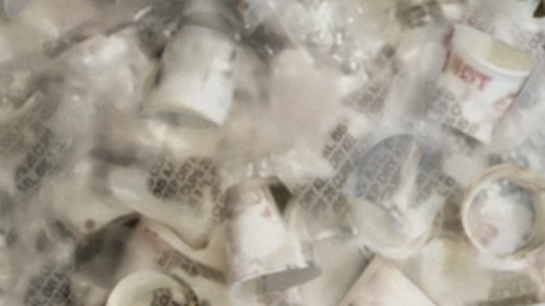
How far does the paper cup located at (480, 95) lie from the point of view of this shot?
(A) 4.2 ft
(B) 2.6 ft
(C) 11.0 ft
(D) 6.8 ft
A
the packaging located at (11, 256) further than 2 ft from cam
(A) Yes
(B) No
A
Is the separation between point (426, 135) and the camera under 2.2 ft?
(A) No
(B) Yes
A
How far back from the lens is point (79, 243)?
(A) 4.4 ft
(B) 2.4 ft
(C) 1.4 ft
A
